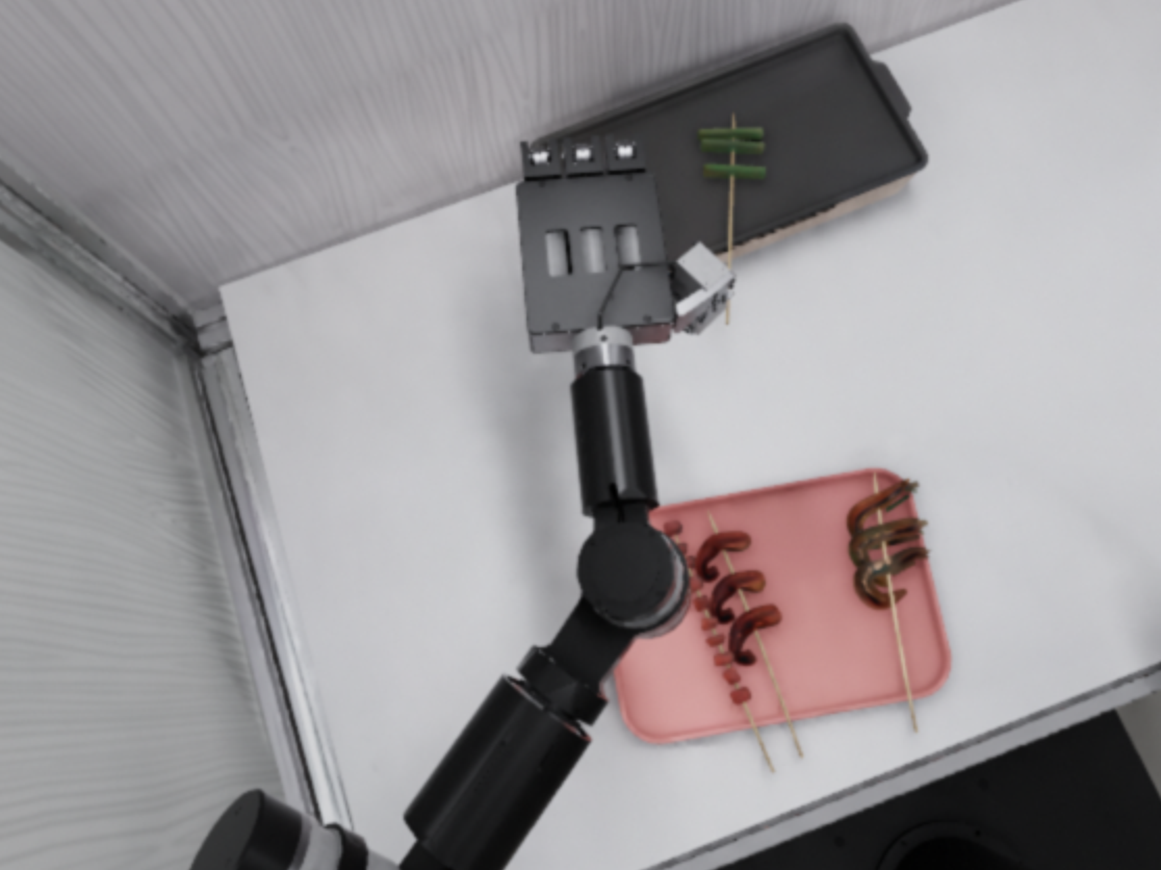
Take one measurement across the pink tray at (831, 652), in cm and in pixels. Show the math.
True span ~ 21.5 cm
Edge pixels: (773, 484), (815, 716)
Apparent span = sqrt((815 - 773)**2 + (716 - 484)**2) = 236 px
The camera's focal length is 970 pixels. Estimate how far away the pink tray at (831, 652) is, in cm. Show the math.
Distance = focal length * true span / apparent span = 970 * 21.5 / 236 = 88.4 cm
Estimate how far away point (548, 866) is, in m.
0.861
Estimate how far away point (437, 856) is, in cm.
57.9
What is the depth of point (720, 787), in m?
0.870
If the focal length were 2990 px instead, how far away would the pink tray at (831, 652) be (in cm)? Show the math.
Distance = focal length * true span / apparent span = 2990 * 21.5 / 236 = 272.4 cm
